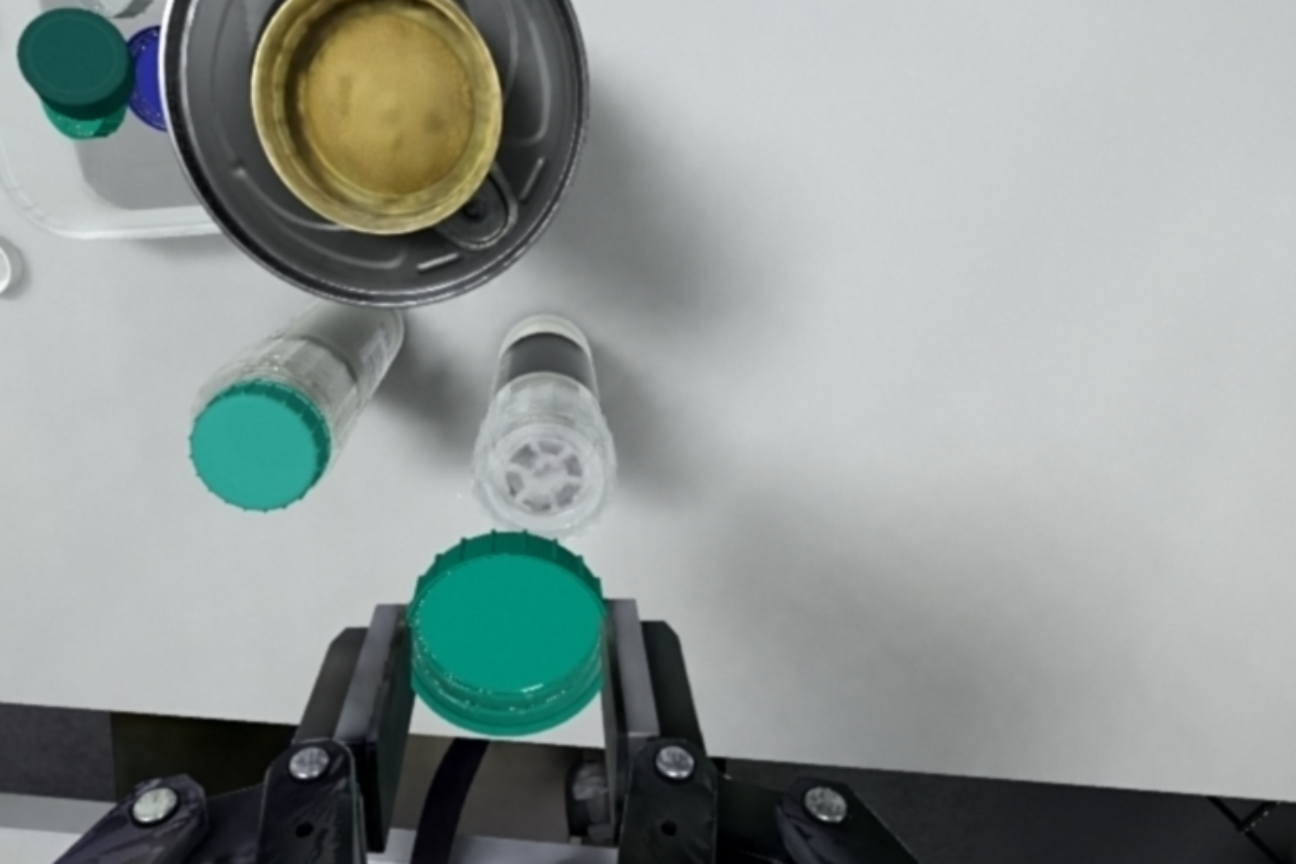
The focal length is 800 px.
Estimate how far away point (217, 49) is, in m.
0.141
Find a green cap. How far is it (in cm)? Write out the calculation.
Location: (93, 72)
Edge pixels: (41, 98), (115, 25)
Size in pixels = √((115 - 41)² + (98 - 25)²) = 104 px
Actual size ≈ 4.0 cm
Distance from the camera = focal length · actual size / size in pixels = 800 · 4.0 / 104 = 30.8 cm
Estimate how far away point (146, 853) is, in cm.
9.8
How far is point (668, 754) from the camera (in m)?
0.110
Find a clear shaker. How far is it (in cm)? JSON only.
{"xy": [554, 475], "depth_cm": 24.9}
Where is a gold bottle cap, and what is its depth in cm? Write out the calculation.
Location: (393, 113)
Edge pixels: (267, 155), (486, 46)
Size in pixels = √((486 - 267)² + (155 - 46)²) = 245 px
Actual size ≈ 4.0 cm
Distance from the camera = focal length · actual size / size in pixels = 800 · 4.0 / 245 = 13.1 cm
